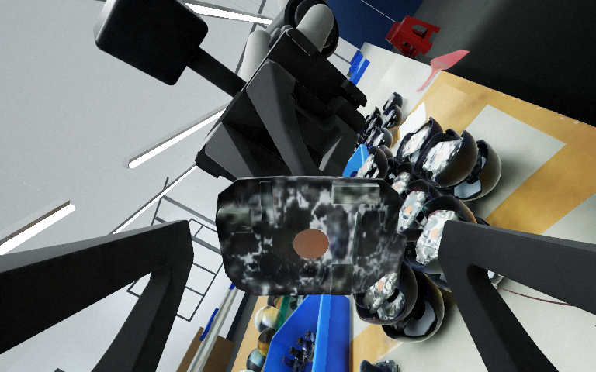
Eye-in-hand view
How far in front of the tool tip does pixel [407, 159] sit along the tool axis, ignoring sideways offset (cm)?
39.3 cm
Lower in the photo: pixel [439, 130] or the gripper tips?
the gripper tips
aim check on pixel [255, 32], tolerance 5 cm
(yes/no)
no
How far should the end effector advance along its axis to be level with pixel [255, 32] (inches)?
7.7 in
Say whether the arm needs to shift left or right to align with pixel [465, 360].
right
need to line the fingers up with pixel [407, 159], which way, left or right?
right
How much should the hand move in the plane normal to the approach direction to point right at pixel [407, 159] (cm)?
right by 18.5 cm, down by 8.8 cm
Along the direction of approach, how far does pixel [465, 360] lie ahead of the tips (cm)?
11.5 cm
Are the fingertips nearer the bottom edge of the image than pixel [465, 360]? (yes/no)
no
